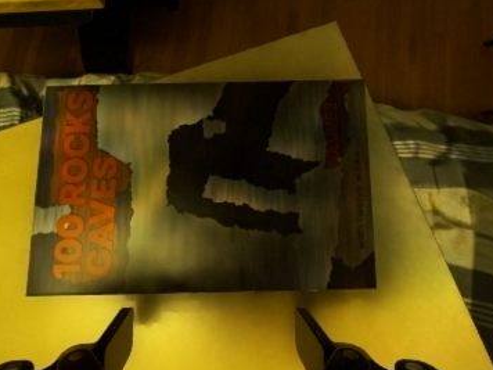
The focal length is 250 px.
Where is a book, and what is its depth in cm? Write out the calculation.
Location: (165, 168)
Edge pixels: (36, 191), (371, 184)
Apparent span = √((371 − 36)² + (191 − 184)²) = 335 px
True span ≈ 16.9 cm
Depth = focal length × true span / apparent span = 250 × 16.9 / 335 = 12.6 cm
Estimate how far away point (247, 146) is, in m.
0.13
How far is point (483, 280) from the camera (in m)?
0.52
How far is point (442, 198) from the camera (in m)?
0.52
